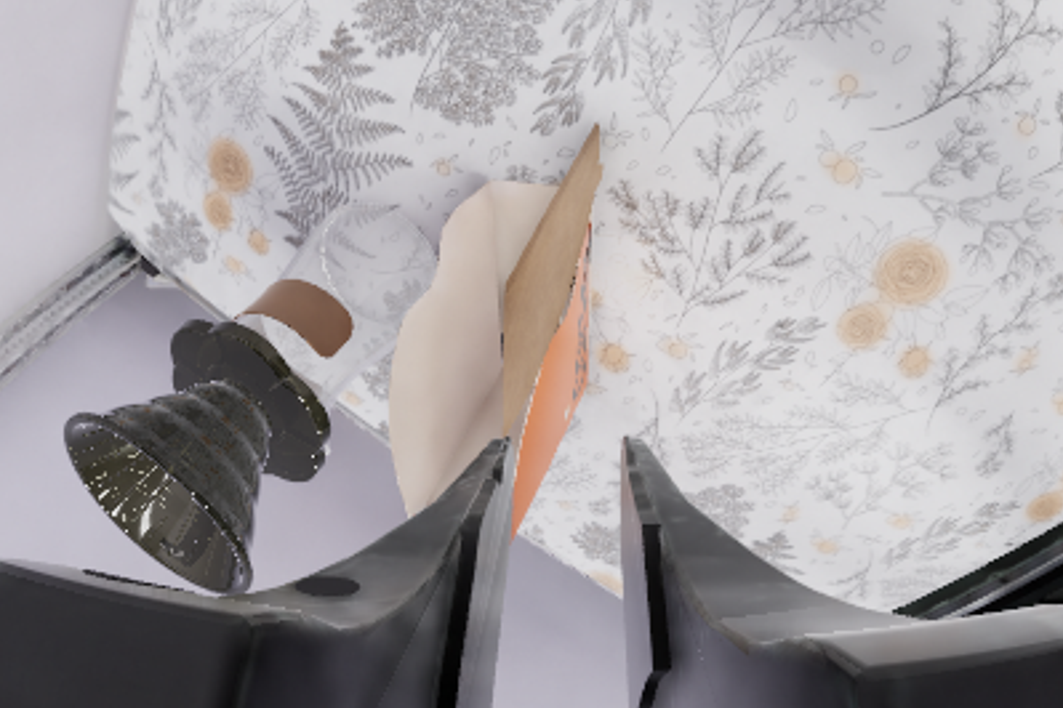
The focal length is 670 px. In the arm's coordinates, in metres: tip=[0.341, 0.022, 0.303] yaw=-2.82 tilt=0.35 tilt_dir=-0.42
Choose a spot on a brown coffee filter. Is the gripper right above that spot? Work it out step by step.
Brown coffee filter: pixel (534, 312)
Where the gripper would land: (690, 131)
Error right in the picture ≈ -0.056 m
Error up in the picture ≈ -0.073 m
Picture right, in the arm's axes = (cos(yaw), sin(yaw)) = (cos(-2.82), sin(-2.82)) = (-0.949, -0.316)
Picture up, in the arm's axes = (-sin(yaw), cos(yaw)) = (0.316, -0.949)
Move = error right * picture right + error up * picture up = -0.056 * (-0.949, -0.316) + (-0.073) * (0.316, -0.949) = (0.030, 0.087) m
Target = tip + move = (0.341, 0.022) + (0.030, 0.087) = (0.371, 0.109) m
Length of the move = sqrt(0.030^2 + 0.087^2) = 0.092 m
Lined up (within 0.02 m)? 0.092 >= 0.02, so no
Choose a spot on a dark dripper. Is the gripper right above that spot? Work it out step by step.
Dark dripper: pixel (182, 504)
Where the gripper would land: (690, 131)
Error right in the picture ≈ -0.200 m
Error up in the picture ≈ -0.134 m
Picture right, in the arm's axes = (cos(yaw), sin(yaw)) = (cos(-2.82), sin(-2.82)) = (-0.949, -0.316)
Picture up, in the arm's axes = (-sin(yaw), cos(yaw)) = (0.316, -0.949)
Move = error right * picture right + error up * picture up = -0.200 * (-0.949, -0.316) + (-0.134) * (0.316, -0.949) = (0.147, 0.190) m
Target = tip + move = (0.341, 0.022) + (0.147, 0.190) = (0.488, 0.212) m
Length of the move = sqrt(0.147^2 + 0.190^2) = 0.240 m
Lined up (within 0.02 m)? 0.240 >= 0.02, so no
